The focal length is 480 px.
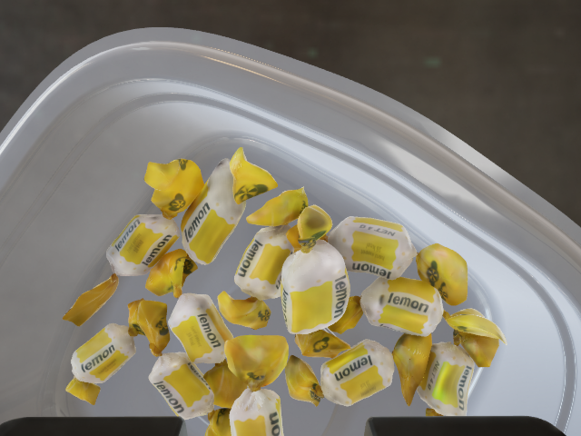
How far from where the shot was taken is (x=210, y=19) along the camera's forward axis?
6.51 inches

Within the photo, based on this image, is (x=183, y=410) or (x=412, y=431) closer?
(x=412, y=431)

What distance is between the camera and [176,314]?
15.5 cm

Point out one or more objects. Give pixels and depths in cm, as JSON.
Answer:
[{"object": "sweet", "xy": [257, 361], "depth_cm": 13.8}]

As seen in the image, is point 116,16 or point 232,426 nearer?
point 232,426

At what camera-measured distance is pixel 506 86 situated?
0.157m

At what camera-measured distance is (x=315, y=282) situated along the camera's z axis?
14.2 cm

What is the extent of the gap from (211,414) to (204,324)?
0.109 ft

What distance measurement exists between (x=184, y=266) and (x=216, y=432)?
57mm

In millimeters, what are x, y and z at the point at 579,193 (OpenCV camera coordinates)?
(93, -8, 157)

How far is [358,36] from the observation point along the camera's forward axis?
0.528ft

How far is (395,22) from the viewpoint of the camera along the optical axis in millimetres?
159

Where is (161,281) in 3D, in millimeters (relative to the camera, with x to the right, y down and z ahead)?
(-44, 22, 162)

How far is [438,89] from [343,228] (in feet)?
0.186

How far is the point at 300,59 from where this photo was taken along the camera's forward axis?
6.42 inches

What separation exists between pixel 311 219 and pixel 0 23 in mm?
137

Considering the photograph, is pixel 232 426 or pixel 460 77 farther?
pixel 460 77

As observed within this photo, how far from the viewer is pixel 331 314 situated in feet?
0.484
